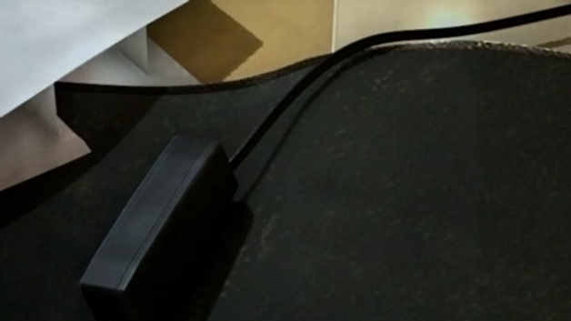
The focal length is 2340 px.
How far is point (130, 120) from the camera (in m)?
0.655
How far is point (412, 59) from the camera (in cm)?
64.6
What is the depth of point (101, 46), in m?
0.648
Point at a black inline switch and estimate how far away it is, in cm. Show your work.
Pixel: (174, 225)
Opposite edges: (122, 211), (196, 258)
Size in the image = sqrt((196 - 122)^2 + (258 - 211)^2) = 88 px
Actual size: about 2.4 cm
Depth = focal length * actual size / size in the image = 2340 * 2.4 / 88 = 63.8 cm
